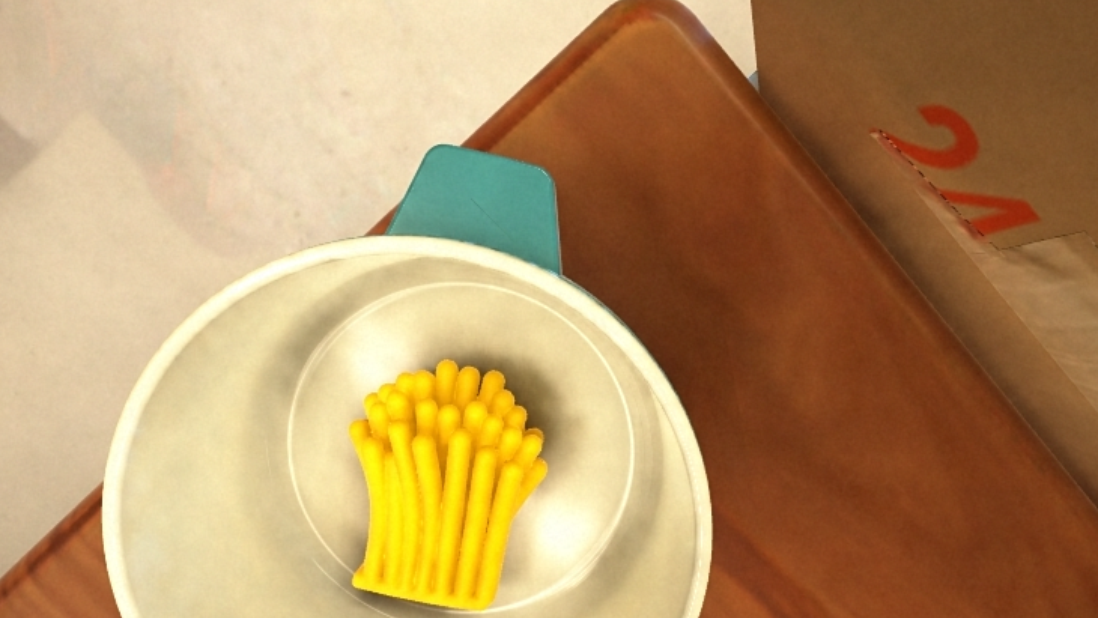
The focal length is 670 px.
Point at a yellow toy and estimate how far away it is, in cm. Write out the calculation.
Location: (439, 460)
Edges: (417, 601), (464, 368)
Apparent size = √((464 − 417)² + (601 − 368)²) = 238 px
Real size ≈ 6.4 cm
Depth = focal length × real size ÷ apparent size = 670 × 6.4 ÷ 238 = 18.0 cm
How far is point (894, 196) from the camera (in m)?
0.215
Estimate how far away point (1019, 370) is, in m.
0.237
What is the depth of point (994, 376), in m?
0.260
